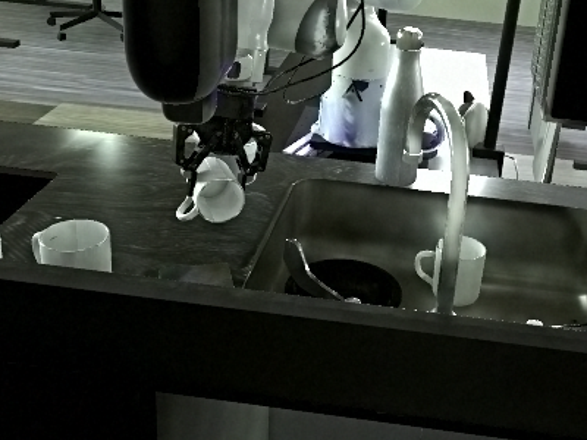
Query: What's the distance to the white mug at 222,200 from the camera position (feet)? Just the number.
Result: 4.0
Query: Can you tell how far the spot at 160,184 is from the camera (feet)? Just the number.
Result: 4.3
Query: What depth would a depth sensor at the camera report for the spot at 342,283 (feet)? Just the number.
Result: 4.3
Query: Camera-to-spot at 140,15 range (feet)? Just the number.
Result: 2.4
Query: Please tell me the depth of the spot at 313,87 as seen from the camera. Answer in feet. Just the number.
Result: 7.1
